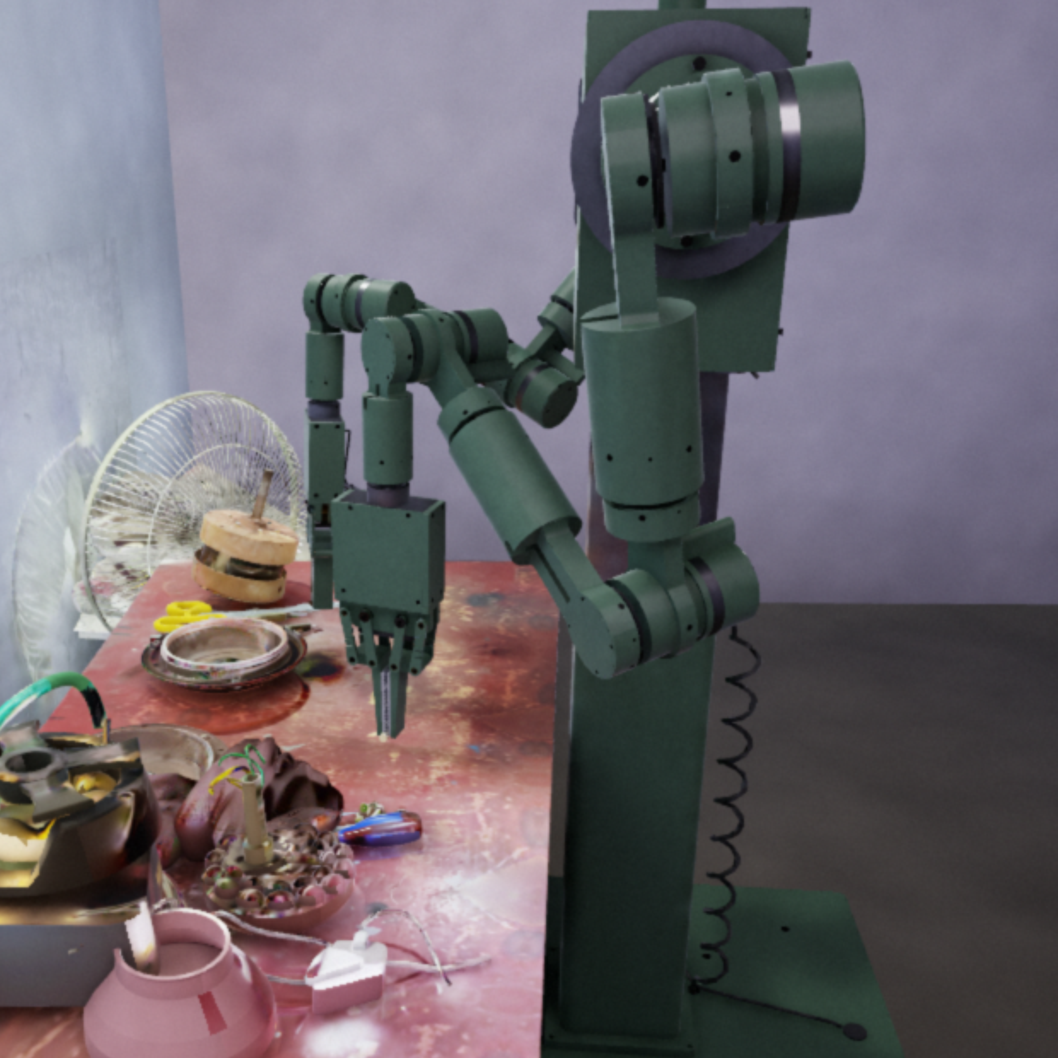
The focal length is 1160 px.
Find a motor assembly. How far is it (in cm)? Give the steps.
Location: (234, 545)
Endpoints: (233, 600), (267, 467)
Size in the image = sqrt((267 - 233)^2 + (600 - 467)^2) = 137 px
Physical size ≈ 18.6 cm
Depth = focal length * physical size / size in the image = 1160 * 18.6 / 137 = 157.5 cm
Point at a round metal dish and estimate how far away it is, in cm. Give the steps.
Location: (210, 661)
Endpoints: (142, 656), (305, 656)
Size in the image = 305 - 142 = 163 px
Physical size ≈ 19.5 cm
Depth = focal length * physical size / size in the image = 1160 * 19.5 / 163 = 138.8 cm
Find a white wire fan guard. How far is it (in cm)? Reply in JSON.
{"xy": [149, 413], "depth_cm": 186.0}
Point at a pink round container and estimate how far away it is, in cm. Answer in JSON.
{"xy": [197, 1007], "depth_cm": 77.8}
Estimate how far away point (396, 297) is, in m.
1.218
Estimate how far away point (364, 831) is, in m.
1.037
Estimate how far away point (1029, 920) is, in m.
2.147
